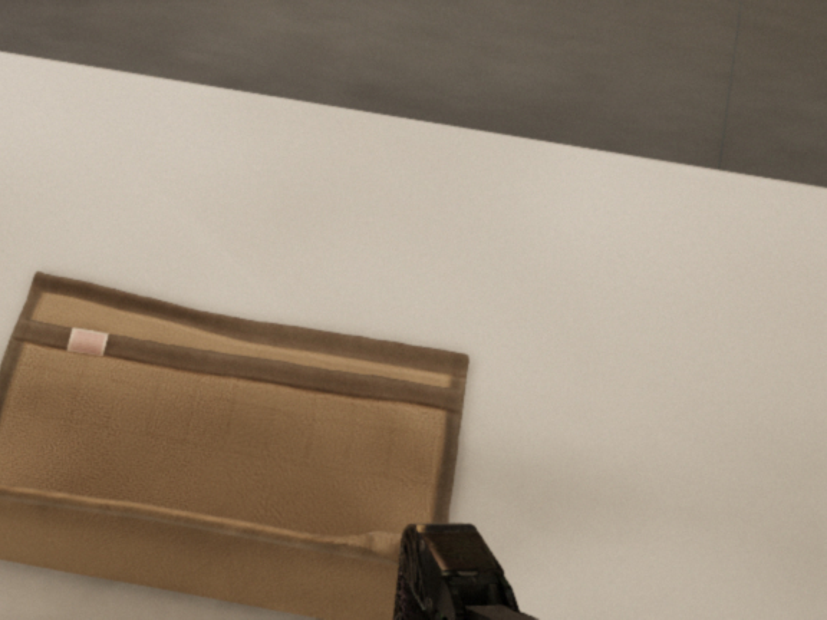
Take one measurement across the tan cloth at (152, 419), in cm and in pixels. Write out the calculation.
Actual size ≈ 20.2 cm
Opposite edges: (122, 582), (174, 304)
Apparent size = sqrt((174 - 122)^2 + (582 - 304)^2) = 283 px
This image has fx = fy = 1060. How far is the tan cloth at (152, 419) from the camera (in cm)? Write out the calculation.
Distance from the camera = focal length * actual size / apparent size = 1060 * 20.2 / 283 = 75.7 cm
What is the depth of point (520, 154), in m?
0.803
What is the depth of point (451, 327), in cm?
75.9
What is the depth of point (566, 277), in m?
0.765
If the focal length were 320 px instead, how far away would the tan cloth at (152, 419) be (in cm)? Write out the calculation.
Distance from the camera = focal length * actual size / apparent size = 320 * 20.2 / 283 = 22.8 cm
